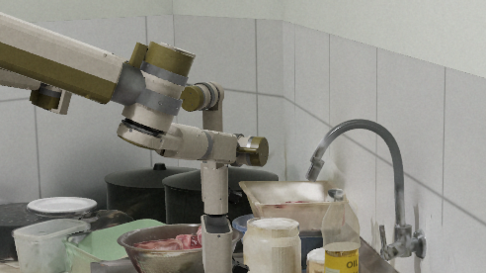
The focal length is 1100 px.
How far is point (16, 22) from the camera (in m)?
1.42
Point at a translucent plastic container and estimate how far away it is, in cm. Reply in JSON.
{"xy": [36, 238], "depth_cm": 267.1}
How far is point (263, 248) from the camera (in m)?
2.17
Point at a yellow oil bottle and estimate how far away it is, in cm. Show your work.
Location: (343, 266)
Endpoints: (325, 255), (358, 255)
Size in pixels = 358 - 325 = 33 px
True size ≈ 6.3 cm
Distance from the camera = focal length × true size / size in pixels = 1100 × 6.3 / 33 = 210.0 cm
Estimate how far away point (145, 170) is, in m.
3.21
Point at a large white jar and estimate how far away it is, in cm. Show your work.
Location: (273, 270)
Endpoints: (244, 260), (301, 259)
Size in pixels = √((301 - 244)² + (260 - 259)²) = 57 px
True size ≈ 11.4 cm
Distance from the camera = focal length × true size / size in pixels = 1100 × 11.4 / 57 = 220.0 cm
